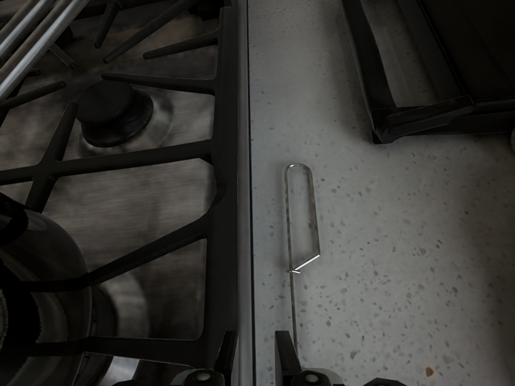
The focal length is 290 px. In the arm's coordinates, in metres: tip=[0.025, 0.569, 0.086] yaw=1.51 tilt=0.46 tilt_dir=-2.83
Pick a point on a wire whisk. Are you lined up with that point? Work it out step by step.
Wire whisk: at (294, 331)
Going straight down, the gripper lands at: (276, 355)
Offset right in the picture ≈ 0.012 m
Offset up in the picture ≈ 0.013 m
Picture right, in the arm's axes = (cos(yaw), sin(yaw)) = (cos(1.51), sin(1.51)) = (0.061, 0.998)
Picture up, in the arm's axes = (-sin(yaw), cos(yaw)) = (-0.998, 0.061)
Move = offset right × picture right + offset up × picture up = 0.012 × (0.061, 0.998) + 0.013 × (-0.998, 0.061) = (-0.012, 0.013) m
New position = tip + move = (0.025, 0.569) + (-0.012, 0.013) = (0.013, 0.582) m
Length of the move = √((-0.012)² + 0.013²) = 0.018 m
Lined up (within 0.02 m)? 0.018 < 0.02, so yes
